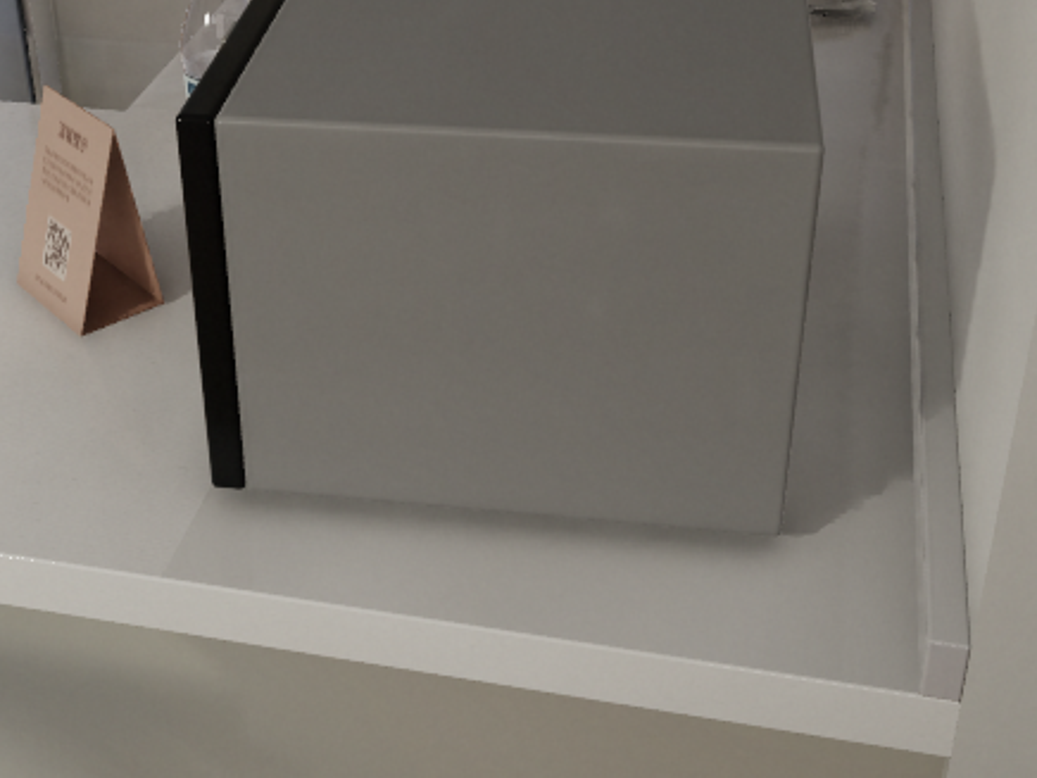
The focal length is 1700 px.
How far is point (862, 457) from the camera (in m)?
1.060
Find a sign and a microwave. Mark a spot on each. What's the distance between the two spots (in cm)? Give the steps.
Sign: at (79, 179), depth ≈ 120.6 cm
Microwave: at (379, 155), depth ≈ 90.5 cm
Difference in the image plane ≈ 20.5 cm
Depth difference = 120.6 − 90.5 = 30.1 cm
Total distance = √(difference in the image plane² + depth difference²) = √(20.5² + 30.1²) = 36.4 cm
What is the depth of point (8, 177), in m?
1.446
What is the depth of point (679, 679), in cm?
92.1
